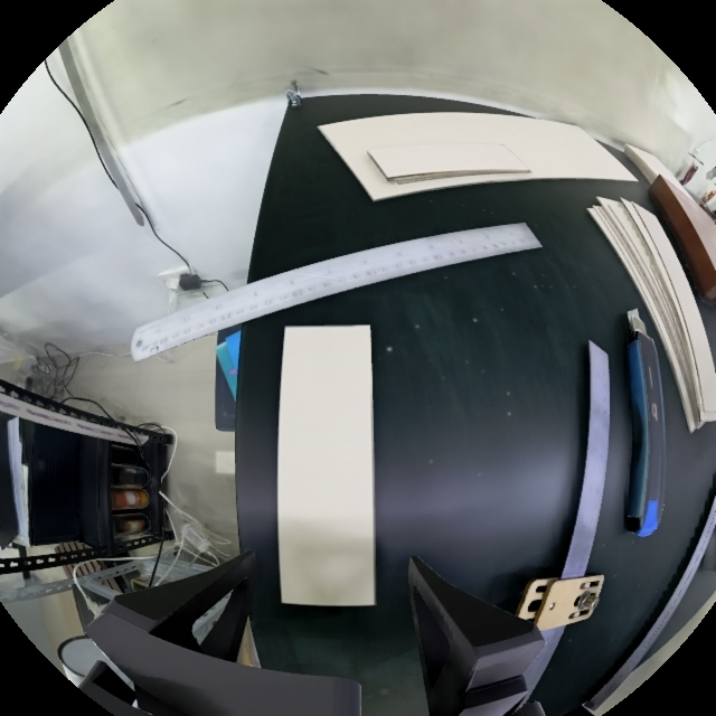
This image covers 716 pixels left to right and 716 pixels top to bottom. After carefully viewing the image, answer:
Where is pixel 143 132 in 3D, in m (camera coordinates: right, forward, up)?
(-0.373, 0.316, 0.393)

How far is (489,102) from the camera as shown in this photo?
0.334 metres

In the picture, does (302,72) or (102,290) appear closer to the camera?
(302,72)

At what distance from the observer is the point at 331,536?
0.134m

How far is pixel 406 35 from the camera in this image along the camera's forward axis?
0.776 ft

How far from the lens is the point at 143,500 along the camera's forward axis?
73.3 centimetres

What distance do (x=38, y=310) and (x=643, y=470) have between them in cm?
160.2

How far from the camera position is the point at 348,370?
16.6 centimetres

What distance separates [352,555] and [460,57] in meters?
0.587

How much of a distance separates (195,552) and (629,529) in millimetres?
1181

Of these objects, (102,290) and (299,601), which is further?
(102,290)

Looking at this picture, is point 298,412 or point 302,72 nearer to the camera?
point 298,412

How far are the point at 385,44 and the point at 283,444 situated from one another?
507mm

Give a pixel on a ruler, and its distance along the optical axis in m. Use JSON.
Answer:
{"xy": [238, 305], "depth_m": 0.183}

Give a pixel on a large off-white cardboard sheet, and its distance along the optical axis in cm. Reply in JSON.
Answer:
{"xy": [554, 140], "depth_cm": 28.6}

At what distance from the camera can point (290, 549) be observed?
0.131 metres

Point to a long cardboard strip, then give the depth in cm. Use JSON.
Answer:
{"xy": [680, 289], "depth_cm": 17.1}

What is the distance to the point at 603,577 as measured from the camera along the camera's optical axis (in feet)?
0.363

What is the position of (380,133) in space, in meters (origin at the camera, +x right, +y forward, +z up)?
(0.025, 0.259, 0.243)

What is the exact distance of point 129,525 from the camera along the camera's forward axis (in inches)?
24.79
